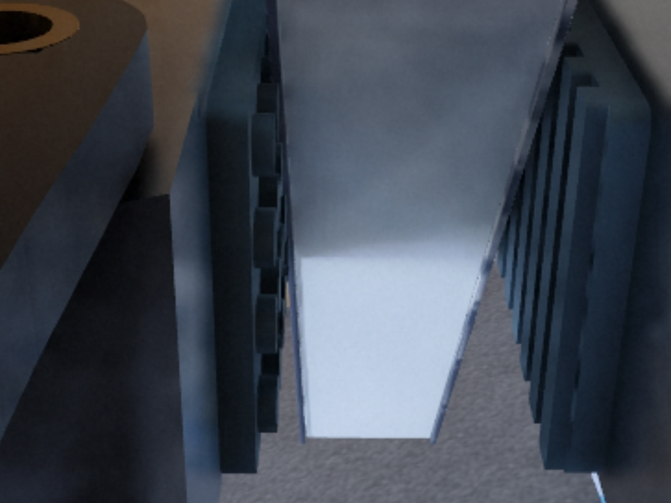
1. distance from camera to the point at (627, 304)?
Roughly 0.06 metres
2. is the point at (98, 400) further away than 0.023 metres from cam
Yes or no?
Yes
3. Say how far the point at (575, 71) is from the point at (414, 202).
Roughly 0.02 metres
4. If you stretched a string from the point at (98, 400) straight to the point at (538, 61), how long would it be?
Roughly 0.03 metres
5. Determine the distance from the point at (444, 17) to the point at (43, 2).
Roughly 0.02 metres
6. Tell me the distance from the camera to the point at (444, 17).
Roughly 0.06 metres
